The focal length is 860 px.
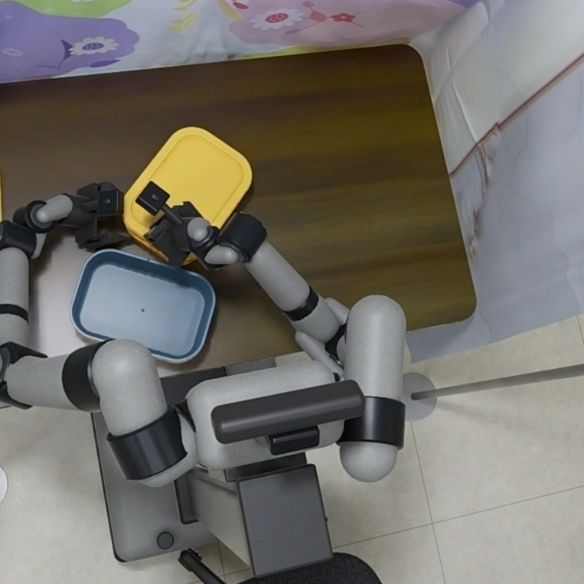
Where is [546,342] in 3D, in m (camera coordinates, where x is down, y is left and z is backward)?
(0.153, -0.771, -2.597)

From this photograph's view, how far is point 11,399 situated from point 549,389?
177.2 centimetres

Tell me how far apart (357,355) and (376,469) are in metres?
0.156

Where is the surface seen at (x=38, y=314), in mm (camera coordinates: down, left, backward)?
(41, 465, -1600)

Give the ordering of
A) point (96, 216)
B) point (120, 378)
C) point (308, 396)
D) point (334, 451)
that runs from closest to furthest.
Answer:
1. point (308, 396)
2. point (120, 378)
3. point (96, 216)
4. point (334, 451)

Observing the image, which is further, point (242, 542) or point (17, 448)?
point (17, 448)

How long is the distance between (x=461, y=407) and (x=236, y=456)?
1.519 metres

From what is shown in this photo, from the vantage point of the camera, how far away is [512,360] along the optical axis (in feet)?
8.419

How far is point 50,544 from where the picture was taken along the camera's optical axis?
7.314ft

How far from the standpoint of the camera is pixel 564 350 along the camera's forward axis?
260.5 cm

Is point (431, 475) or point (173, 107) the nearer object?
point (173, 107)

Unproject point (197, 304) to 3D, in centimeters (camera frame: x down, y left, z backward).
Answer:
(2.3, 17.9, -163.2)

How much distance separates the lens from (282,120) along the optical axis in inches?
69.25

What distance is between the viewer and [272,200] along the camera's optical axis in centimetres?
172.6

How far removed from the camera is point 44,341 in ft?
5.229

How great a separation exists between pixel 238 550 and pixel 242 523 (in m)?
0.115

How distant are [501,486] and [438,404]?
0.984 feet

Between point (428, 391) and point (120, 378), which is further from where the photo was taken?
point (428, 391)

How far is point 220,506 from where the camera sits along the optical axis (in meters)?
1.414

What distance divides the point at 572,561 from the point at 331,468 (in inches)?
30.47

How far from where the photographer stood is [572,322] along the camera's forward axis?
262.6 cm

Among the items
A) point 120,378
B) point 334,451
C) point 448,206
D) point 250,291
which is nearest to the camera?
point 120,378

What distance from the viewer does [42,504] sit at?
224.2 centimetres
